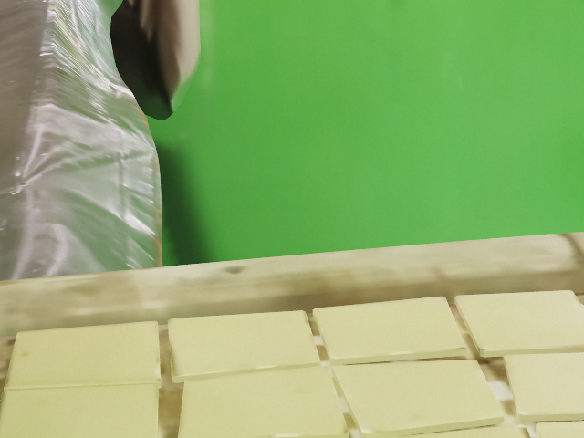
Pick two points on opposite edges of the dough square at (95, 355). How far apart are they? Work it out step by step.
True size ≈ 4.5 cm
Endpoints: (11, 357), (159, 354)
Size in the image = √((159 - 11)² + (357 - 354)²) = 148 px
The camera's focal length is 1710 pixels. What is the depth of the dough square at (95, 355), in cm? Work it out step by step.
Depth = focal length · true size / size in the image = 1710 · 4.5 / 148 = 52.0 cm
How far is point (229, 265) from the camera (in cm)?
56.2
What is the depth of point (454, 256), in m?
0.560
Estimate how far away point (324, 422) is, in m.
0.464
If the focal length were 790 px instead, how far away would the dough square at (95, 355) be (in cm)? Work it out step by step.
Depth = focal length · true size / size in the image = 790 · 4.5 / 148 = 24.0 cm
